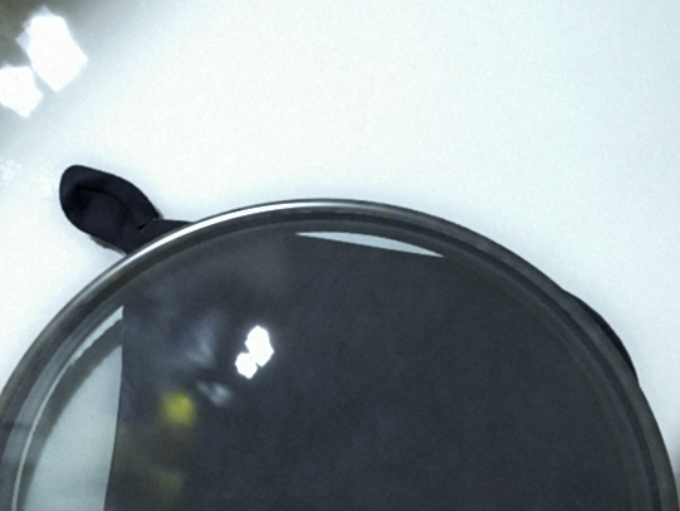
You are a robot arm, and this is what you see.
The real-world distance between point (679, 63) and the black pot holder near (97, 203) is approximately 7 in.
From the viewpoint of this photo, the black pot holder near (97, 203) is 6 in away.
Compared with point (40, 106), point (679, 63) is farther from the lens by 1 in.
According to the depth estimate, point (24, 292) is 6 in from the camera.
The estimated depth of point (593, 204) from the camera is 7 in.
